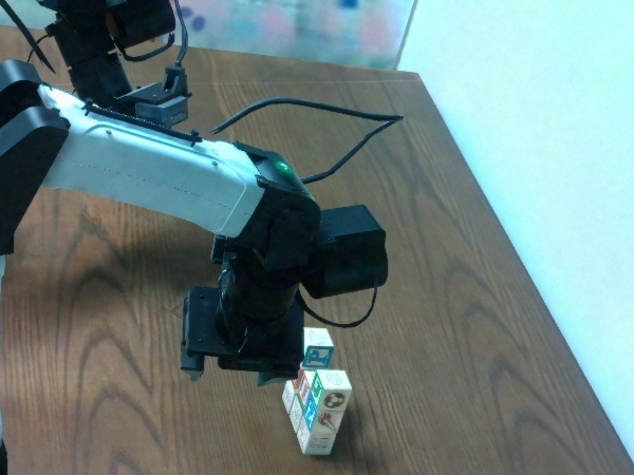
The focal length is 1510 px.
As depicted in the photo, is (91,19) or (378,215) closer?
(91,19)

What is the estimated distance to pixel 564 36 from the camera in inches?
80.46

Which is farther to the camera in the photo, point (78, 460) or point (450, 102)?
point (450, 102)

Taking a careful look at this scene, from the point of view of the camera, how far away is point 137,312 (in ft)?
5.493

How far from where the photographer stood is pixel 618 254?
1.864 m

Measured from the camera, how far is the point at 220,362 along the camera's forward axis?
1.304 metres

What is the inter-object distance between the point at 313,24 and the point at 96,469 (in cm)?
124.8

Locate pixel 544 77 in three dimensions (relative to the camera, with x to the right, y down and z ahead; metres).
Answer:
(0.315, -0.221, 2.092)

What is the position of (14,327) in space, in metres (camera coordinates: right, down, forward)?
(-0.320, 0.096, 1.600)

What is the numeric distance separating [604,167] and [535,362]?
290mm

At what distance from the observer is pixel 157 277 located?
1.740 metres

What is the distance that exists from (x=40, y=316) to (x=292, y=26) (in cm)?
103.6

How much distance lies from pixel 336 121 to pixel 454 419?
0.637 metres

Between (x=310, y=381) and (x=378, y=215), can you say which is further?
(x=378, y=215)

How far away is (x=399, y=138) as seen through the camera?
85.30 inches

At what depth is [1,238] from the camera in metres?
1.059

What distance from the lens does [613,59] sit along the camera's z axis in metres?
1.913

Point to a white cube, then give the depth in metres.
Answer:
[337,384], 1.506 metres
